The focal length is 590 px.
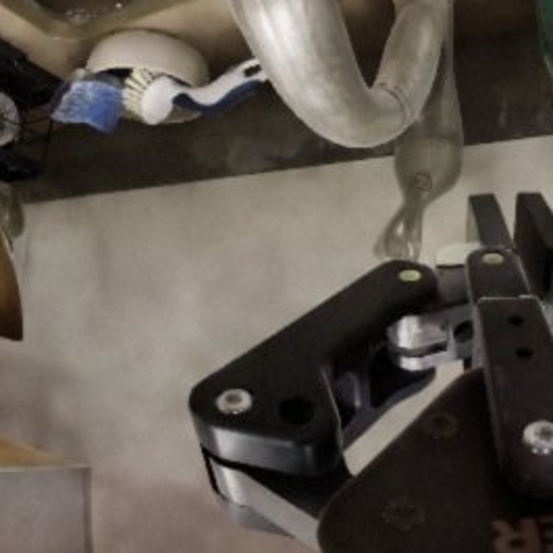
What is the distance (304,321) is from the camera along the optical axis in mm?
106

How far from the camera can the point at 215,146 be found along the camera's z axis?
0.613 metres

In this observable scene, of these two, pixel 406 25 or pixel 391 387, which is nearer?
pixel 391 387

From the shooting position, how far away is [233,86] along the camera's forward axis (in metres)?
0.510

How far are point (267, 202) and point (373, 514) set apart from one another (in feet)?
1.683

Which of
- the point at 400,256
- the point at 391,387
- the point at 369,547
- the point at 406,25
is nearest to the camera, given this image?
the point at 369,547

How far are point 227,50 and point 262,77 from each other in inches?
2.38

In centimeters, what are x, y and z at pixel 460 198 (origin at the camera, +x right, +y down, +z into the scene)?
(15.4, -6.4, 47.0)

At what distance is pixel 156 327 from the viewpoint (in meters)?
0.624

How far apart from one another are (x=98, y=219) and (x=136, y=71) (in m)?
0.227

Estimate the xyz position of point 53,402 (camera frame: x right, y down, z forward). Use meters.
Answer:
(-0.283, 0.165, 0.701)

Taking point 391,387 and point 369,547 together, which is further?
point 391,387

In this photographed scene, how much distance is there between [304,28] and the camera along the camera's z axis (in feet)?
0.668

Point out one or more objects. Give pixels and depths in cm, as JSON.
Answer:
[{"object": "blue sponge", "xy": [90, 88], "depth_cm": 51.1}, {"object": "black dish rack", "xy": [7, 59], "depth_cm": 57.1}, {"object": "tap lever", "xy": [423, 156], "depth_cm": 36.1}]

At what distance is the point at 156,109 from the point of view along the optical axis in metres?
0.535

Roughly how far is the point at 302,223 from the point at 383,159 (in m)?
0.097

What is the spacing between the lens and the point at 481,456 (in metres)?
0.076

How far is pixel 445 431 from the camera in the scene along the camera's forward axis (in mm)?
81
